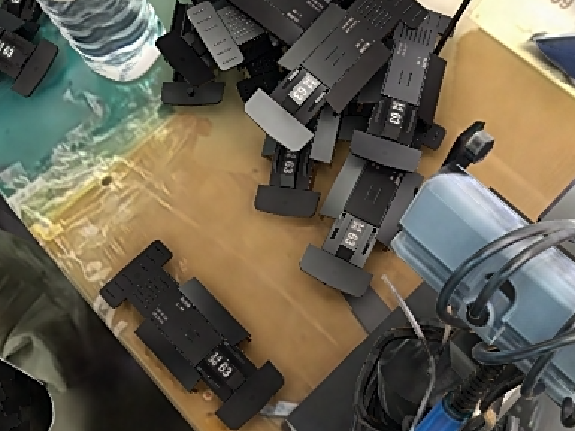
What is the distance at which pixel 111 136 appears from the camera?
528 millimetres

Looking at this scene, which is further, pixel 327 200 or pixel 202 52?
pixel 202 52

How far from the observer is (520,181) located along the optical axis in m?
0.450

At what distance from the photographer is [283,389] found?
1.404 feet

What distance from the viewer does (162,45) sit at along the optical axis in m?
0.490

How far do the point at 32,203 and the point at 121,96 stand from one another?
0.097 m

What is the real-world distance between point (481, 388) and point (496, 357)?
74 millimetres

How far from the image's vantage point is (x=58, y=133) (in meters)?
0.538

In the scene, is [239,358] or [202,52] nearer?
[239,358]

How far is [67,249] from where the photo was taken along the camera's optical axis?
49.8 cm

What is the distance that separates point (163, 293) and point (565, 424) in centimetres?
30.3

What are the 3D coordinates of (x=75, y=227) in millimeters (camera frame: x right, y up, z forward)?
(-139, -9, 504)

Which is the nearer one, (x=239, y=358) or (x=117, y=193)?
(x=239, y=358)

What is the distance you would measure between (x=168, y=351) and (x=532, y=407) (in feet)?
0.701

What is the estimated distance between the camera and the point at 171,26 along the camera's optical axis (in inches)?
21.42

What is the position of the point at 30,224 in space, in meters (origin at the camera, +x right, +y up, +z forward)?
(-0.171, -0.007, 0.512)

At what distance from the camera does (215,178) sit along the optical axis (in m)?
0.497

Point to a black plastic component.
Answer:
(360, 30)
